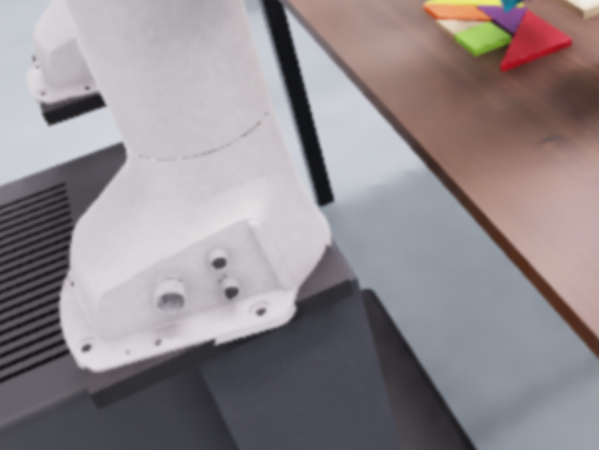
Q: what is distance between the surface at (590,72) and the surface at (177,439)
Measure in cm. Use a full sentence.
A: The surface at (590,72) and the surface at (177,439) are 57 centimeters apart.
Q: Which has more distance from the camera: the surface at (402,128) or the surface at (561,247)? Use a full sentence.
A: Looking at the surface at (561,247) and the surface at (402,128), the one further back is the surface at (402,128).
Q: Would you say the surface at (177,439) or the surface at (522,140) is farther from the camera? Use a full sentence.
A: When the surface at (177,439) and the surface at (522,140) are compared by camera distance, the farther is the surface at (177,439).
Q: depth from camera for the surface at (138,61)
Measure in cm. Use a full sentence.
A: The distance from the camera to the surface at (138,61) is 47 centimeters.
Q: Depth to the surface at (590,72), please. Measure in cm. Use a full sentence.
A: In this image, the depth of the surface at (590,72) is roughly 76 centimeters.
Q: The surface at (346,55) — depth, in cm? Use a full sentence.
A: The z-distance from the camera to the surface at (346,55) is 90 centimeters.
Q: What's the 3D distance the surface at (402,128) to the surface at (522,140), in cm? Reply in plain English.
A: Straight-line distance, the surface at (402,128) to the surface at (522,140): 13 centimeters.
Q: Distance from the surface at (138,61) to the surface at (346,55), in cm? Use a full sentence.
A: The straight-line distance between the surface at (346,55) and the surface at (138,61) is 46 centimeters.
